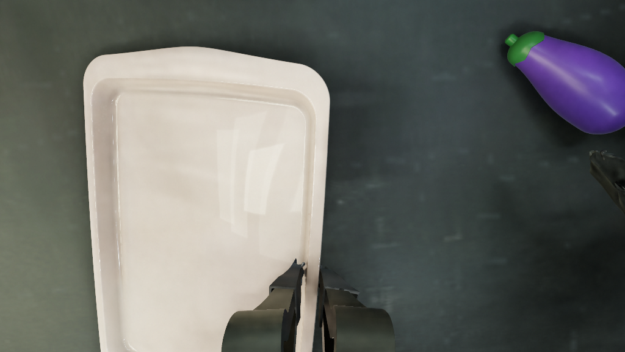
> Figure out the three-component gripper-frame offset to the purple eggplant at (578, 93). Give it in mm.
The move is 139 millimeters right, 99 millimeters up and 10 millimeters forward.
